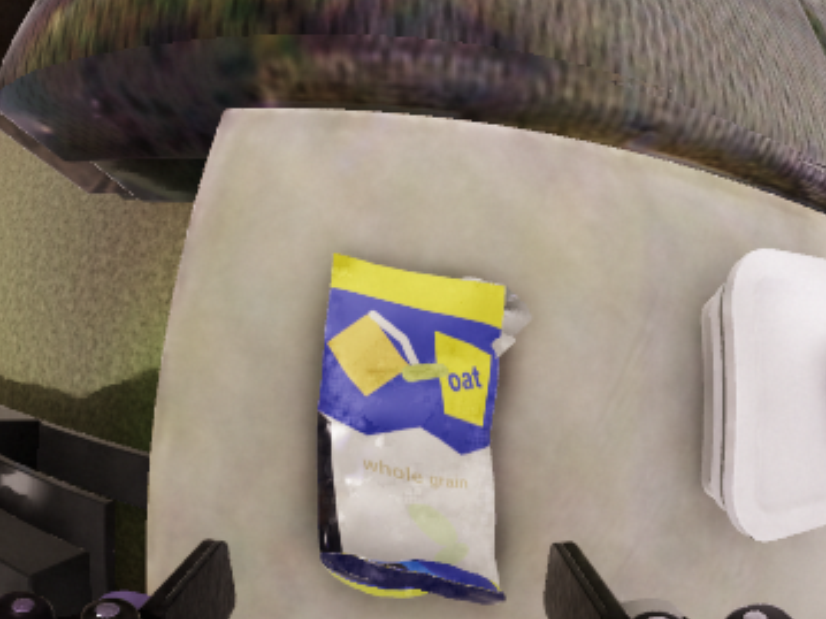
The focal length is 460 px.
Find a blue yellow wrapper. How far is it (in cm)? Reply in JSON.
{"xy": [436, 413], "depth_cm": 13.8}
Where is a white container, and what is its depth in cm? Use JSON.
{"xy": [783, 376], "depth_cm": 12.3}
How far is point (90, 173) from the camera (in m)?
0.491
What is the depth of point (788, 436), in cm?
11.9
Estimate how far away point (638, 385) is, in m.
0.156
